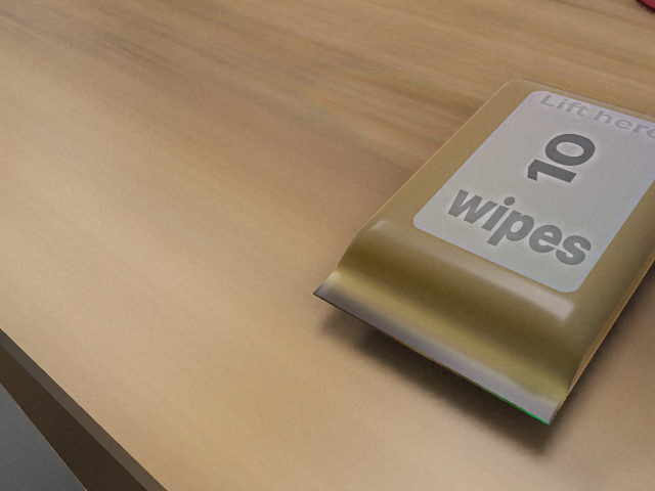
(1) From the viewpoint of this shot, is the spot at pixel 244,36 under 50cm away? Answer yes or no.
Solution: Yes
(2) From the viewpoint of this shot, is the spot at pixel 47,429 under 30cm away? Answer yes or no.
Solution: No
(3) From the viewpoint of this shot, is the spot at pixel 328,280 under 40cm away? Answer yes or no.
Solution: Yes
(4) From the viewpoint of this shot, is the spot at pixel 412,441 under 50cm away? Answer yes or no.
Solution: Yes
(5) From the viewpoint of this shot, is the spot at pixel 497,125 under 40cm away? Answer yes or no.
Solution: Yes
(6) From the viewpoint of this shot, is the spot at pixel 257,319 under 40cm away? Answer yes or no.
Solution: Yes
